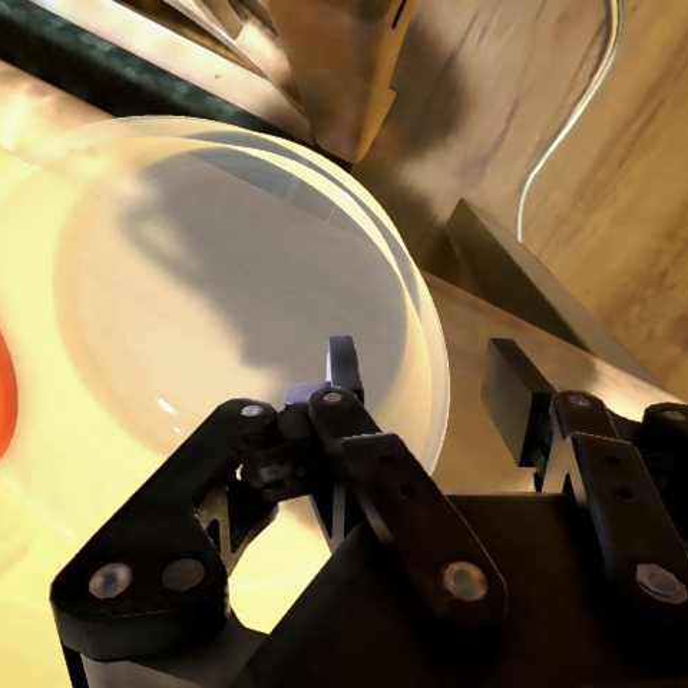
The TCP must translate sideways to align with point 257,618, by 6.3 cm left.
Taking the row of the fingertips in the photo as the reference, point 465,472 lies below it.
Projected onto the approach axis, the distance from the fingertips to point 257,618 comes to 5.7 cm.
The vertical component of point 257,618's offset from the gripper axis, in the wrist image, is 18.1 cm down.
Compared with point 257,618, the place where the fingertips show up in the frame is higher.
